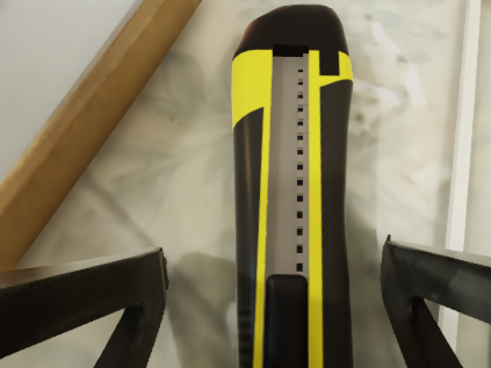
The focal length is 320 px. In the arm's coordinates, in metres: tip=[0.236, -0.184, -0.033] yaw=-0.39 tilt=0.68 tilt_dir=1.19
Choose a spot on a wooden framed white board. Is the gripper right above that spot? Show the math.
Wooden framed white board: pixel (40, 167)
Where the gripper would land: (274, 266)
Offset right in the picture ≈ -0.065 m
Offset up in the picture ≈ 0.025 m
Picture right, in the arm's axes = (cos(yaw), sin(yaw)) = (cos(-0.39), sin(-0.39)) = (0.925, -0.380)
Picture up, in the arm's axes = (-sin(yaw), cos(yaw)) = (0.380, 0.925)
Move = offset right × picture right + offset up × picture up = -0.065 × (0.925, -0.380) + 0.025 × (0.380, 0.925) = (-0.051, 0.048) m
Target = tip + move = (0.236, -0.184) + (-0.051, 0.048) = (0.185, -0.136) m
Distance to move = √((-0.051)² + 0.048²) = 0.070 m
Lined up (within 0.02 m)? 0.070 ≥ 0.02, so no
